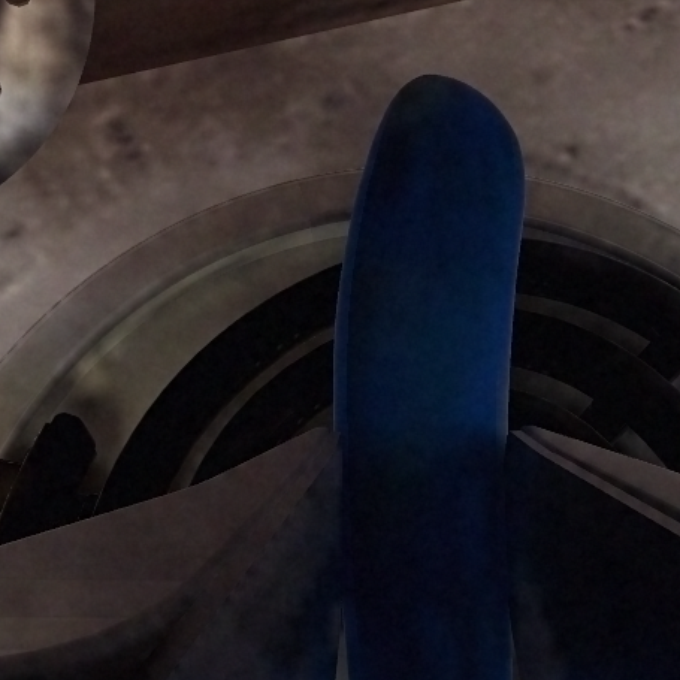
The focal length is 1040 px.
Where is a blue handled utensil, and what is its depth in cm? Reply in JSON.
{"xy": [425, 550], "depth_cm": 9.4}
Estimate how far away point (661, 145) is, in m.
0.167
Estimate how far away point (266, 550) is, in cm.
4.5
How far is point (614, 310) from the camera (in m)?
0.136
